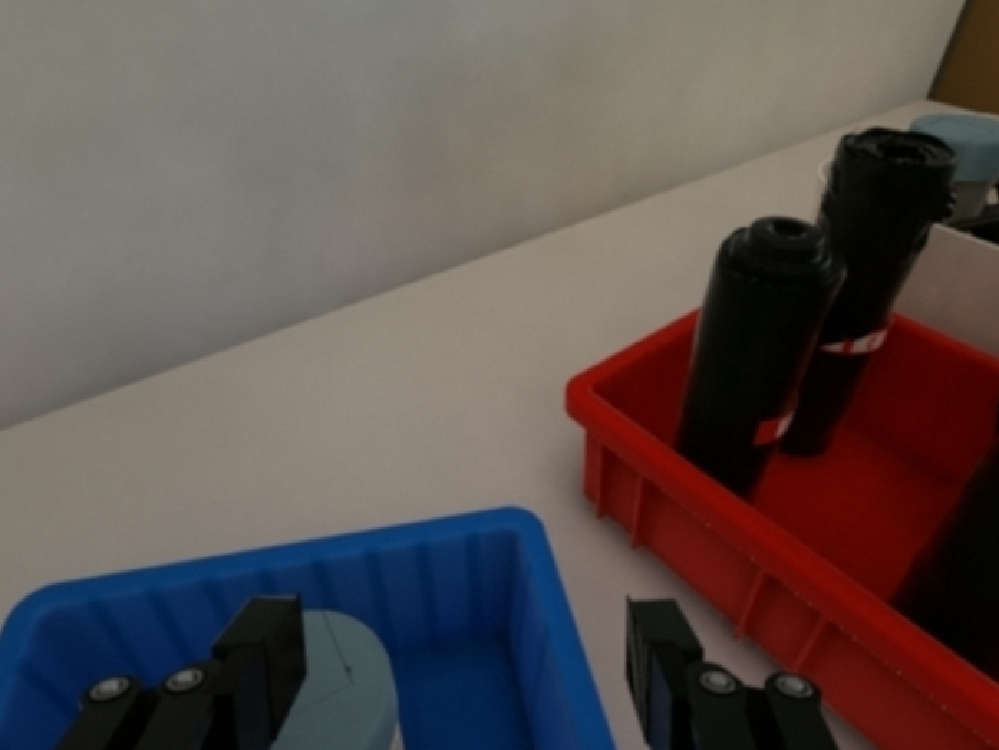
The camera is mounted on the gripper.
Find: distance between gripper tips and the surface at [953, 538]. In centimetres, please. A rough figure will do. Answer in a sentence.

I estimate 16cm.

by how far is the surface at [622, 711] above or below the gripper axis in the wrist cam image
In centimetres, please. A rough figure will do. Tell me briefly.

10cm down.

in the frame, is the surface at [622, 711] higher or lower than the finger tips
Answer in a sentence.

In the frame, the surface at [622, 711] appears lower than the finger tips.

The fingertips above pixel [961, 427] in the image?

No.

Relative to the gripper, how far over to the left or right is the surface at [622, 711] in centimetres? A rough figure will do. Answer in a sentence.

It's 5cm to the right.

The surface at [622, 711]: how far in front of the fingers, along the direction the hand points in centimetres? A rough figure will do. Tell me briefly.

Still 11cm.

